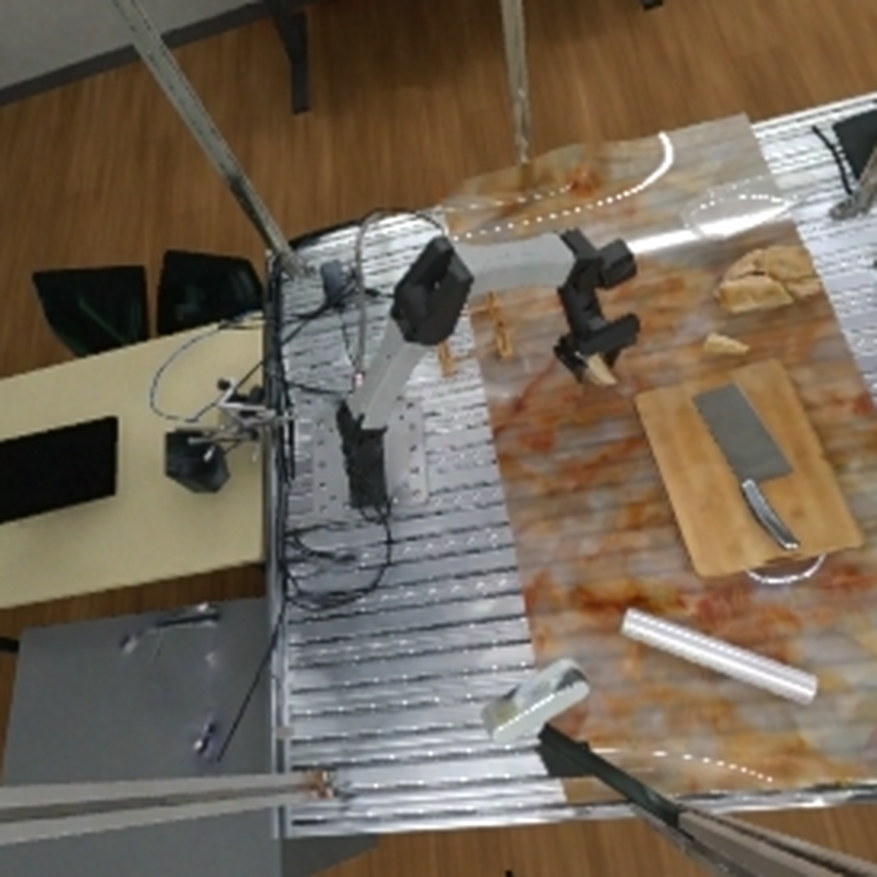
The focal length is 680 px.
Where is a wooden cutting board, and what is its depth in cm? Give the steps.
Location: (830, 526)
Edge pixels: (669, 504), (822, 448)
Span in pixels = sqrt((822 - 669)**2 + (504 - 448)**2) = 163 px
Real span ~ 24.6 cm
Depth = focal length * real span / span in pixels = 680 * 24.6 / 163 = 102.6 cm
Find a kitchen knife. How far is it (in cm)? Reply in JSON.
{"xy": [724, 424], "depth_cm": 110.5}
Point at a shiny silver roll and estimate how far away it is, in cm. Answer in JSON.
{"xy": [673, 641], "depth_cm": 98.9}
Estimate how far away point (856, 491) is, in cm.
103.6
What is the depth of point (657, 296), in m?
1.25
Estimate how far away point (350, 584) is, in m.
1.20
